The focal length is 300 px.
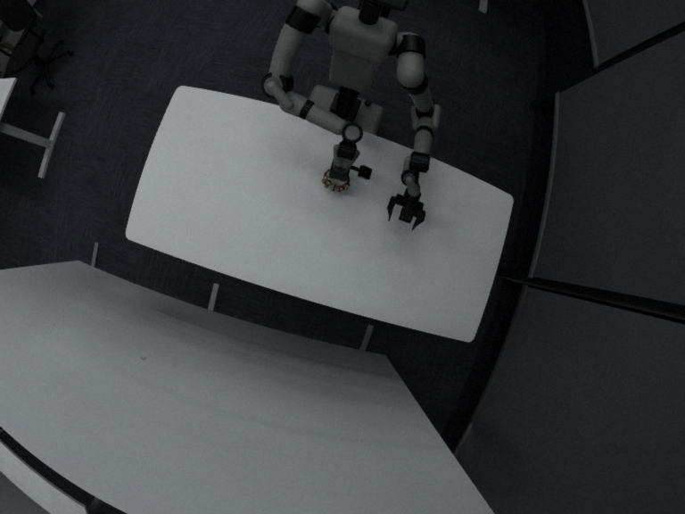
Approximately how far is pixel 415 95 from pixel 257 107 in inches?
25.18

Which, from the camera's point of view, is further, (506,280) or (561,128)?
(506,280)

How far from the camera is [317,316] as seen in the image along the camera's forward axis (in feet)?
6.28

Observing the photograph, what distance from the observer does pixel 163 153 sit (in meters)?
1.05

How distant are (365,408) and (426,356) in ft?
3.34

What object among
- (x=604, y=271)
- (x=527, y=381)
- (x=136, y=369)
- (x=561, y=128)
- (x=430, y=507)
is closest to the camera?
(x=430, y=507)

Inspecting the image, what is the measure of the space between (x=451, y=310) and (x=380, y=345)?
2.825ft

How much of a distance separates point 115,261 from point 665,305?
3167mm

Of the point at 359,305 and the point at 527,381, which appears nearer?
the point at 359,305

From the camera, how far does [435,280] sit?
47.76 inches

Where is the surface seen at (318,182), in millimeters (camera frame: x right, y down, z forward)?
(-92, -291, 1136)

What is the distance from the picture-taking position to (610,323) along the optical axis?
37.59 inches

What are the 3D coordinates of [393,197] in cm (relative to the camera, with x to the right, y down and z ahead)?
(18.4, -21.3, 104.1)

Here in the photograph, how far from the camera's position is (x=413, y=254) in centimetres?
119.5

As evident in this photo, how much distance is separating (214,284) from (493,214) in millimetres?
1663

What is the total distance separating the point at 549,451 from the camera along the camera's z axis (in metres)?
1.00

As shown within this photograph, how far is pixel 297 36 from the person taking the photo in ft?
2.17

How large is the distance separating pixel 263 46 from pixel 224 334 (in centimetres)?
198.2

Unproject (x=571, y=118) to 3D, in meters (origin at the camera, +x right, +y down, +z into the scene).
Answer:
(1.565, -0.949, 1.454)

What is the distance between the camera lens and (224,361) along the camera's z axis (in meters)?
1.19

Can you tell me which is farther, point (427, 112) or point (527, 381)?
point (527, 381)

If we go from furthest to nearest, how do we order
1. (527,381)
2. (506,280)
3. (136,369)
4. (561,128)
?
(506,280)
(561,128)
(527,381)
(136,369)

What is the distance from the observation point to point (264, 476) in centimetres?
60.8
